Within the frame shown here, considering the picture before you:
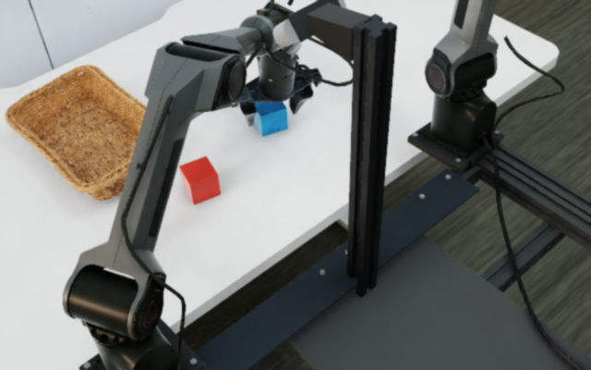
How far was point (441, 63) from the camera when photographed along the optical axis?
1.033m

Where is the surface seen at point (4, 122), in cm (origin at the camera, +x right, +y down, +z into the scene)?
(-54.6, -11.7, 133.2)

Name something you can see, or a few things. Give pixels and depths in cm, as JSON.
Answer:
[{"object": "brown wicker basket", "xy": [130, 122], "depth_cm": 127.6}, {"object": "red cube", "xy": [208, 188], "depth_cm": 115.7}]

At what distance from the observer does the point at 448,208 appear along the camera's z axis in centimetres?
105.9

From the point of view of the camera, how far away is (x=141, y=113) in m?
1.239

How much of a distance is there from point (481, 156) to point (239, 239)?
404 mm

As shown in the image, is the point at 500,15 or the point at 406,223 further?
the point at 500,15

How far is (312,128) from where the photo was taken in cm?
128.9

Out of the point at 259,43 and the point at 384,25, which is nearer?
the point at 384,25

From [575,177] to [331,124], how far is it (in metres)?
1.224

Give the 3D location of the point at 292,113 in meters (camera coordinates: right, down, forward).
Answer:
(-0.006, -0.133, 1.320)

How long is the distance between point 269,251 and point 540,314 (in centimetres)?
106.3

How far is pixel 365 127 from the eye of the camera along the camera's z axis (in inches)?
30.15

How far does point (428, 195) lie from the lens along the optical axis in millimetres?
1078

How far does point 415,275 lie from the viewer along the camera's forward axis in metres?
1.007

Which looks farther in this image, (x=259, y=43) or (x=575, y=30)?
(x=575, y=30)

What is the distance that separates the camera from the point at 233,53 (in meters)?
0.860

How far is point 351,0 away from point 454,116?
58.6 cm
